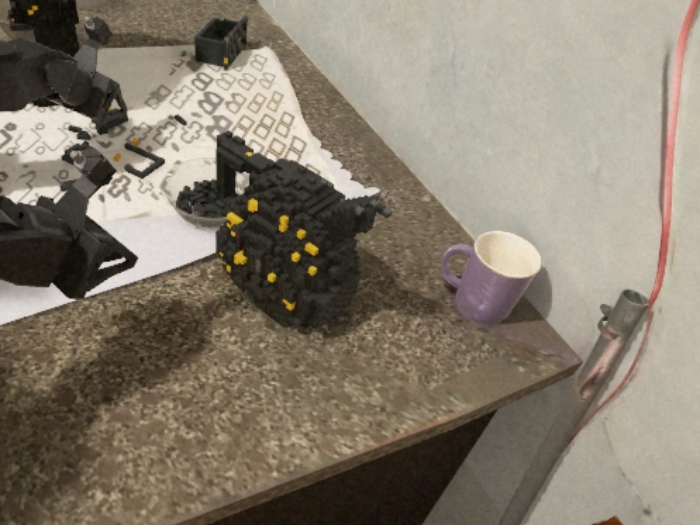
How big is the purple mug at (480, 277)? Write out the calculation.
Physical span ≈ 12.3 cm
Opposite edges: (460, 307), (511, 233)
Span in the image = √((511 - 460)² + (307 - 233)²) = 90 px
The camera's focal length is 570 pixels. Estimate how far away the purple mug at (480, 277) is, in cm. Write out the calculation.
Distance = focal length × physical span / span in the image = 570 × 12.3 / 90 = 77.9 cm
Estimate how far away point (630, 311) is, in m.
0.664
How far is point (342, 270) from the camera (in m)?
0.725
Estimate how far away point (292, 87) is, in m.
1.164
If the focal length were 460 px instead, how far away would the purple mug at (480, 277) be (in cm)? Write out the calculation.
Distance = focal length × physical span / span in the image = 460 × 12.3 / 90 = 62.9 cm
